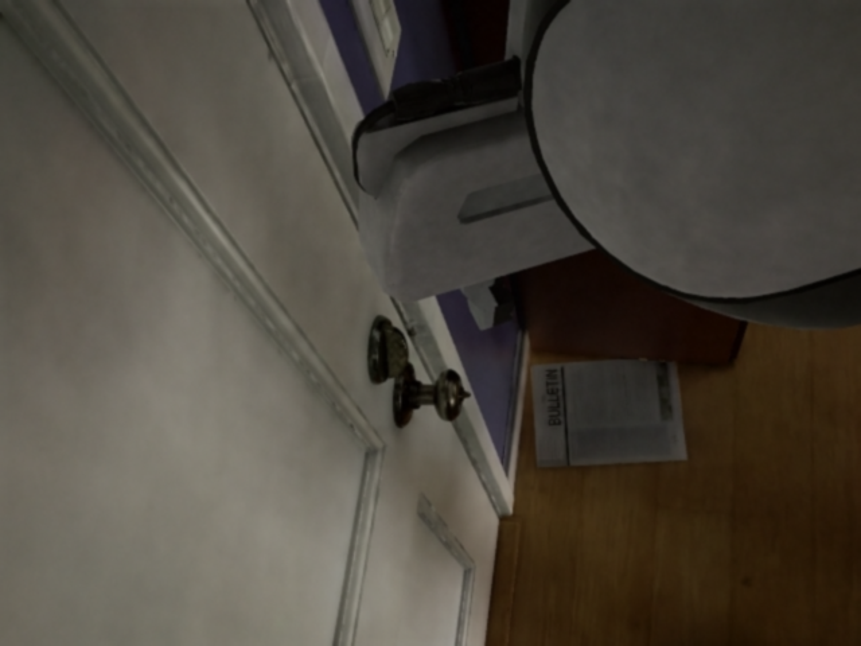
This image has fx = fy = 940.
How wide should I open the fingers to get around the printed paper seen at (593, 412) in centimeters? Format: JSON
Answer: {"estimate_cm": 28}
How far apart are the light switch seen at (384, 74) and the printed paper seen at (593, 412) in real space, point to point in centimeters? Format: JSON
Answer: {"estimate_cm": 117}
